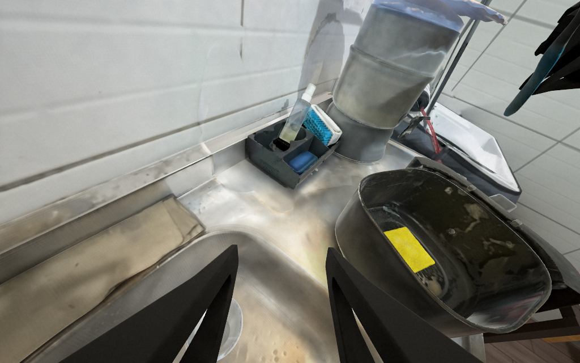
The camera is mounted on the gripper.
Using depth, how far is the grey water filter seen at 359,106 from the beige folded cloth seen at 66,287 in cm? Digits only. 59.9
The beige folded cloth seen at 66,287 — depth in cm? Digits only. 22.7
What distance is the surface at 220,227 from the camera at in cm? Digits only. 32.9
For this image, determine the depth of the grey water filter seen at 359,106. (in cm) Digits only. 48.4
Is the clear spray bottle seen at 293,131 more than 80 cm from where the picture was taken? no
